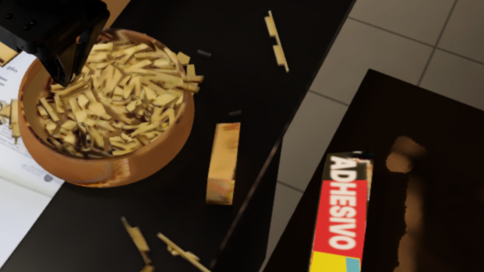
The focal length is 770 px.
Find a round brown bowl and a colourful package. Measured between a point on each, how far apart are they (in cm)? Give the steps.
Round brown bowl: at (136, 160), depth ≈ 65.4 cm
Colourful package: at (329, 238), depth ≈ 71.2 cm
Difference in the image plane ≈ 19.0 cm
Depth difference = 71.2 - 65.4 = 5.8 cm
Total distance = √(difference in the image plane² + depth difference²) = √(19.0² + 5.8²) = 19.9 cm
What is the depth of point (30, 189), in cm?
68.4
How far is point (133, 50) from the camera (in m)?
0.734
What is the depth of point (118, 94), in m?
0.710
